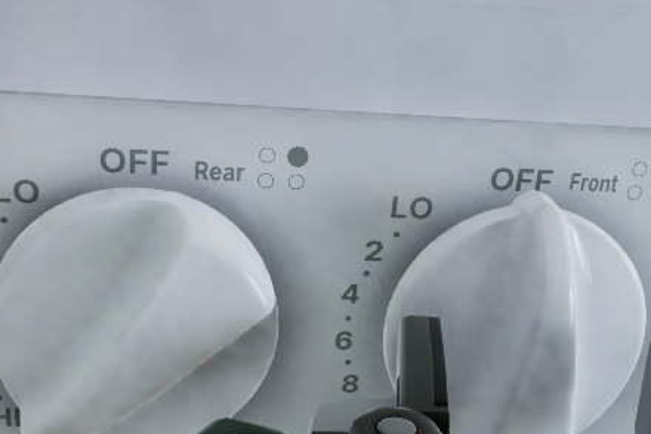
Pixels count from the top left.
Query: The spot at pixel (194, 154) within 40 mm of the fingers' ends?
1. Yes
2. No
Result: 2
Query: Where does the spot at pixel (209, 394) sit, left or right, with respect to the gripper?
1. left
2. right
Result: 1
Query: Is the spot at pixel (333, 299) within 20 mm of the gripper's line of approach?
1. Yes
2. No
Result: 2
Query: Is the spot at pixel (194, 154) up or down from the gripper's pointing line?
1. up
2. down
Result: 1
